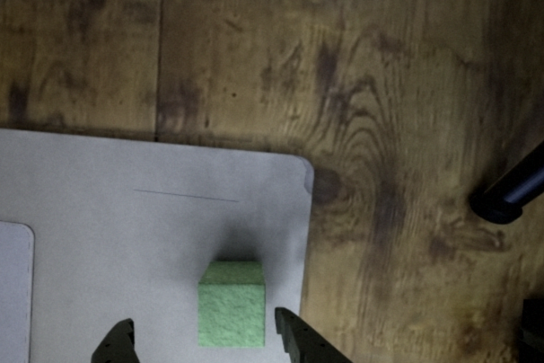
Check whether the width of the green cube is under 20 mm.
no
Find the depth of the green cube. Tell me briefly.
Around 108 mm.
